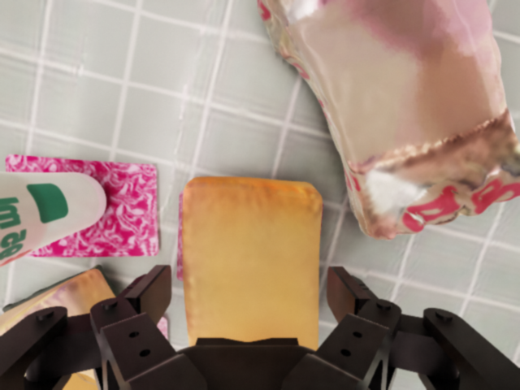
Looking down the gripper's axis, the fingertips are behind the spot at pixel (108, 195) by 1.2 centimeters.
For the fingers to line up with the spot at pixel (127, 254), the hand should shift 7.4 centimeters left.
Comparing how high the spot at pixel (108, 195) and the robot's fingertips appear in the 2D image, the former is higher.
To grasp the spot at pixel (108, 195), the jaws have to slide left.
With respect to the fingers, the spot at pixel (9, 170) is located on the left.
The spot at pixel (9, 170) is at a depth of 14.6 centimeters.
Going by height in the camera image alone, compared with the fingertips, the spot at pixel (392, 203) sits higher.
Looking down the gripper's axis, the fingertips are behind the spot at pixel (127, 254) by 1.2 centimeters.
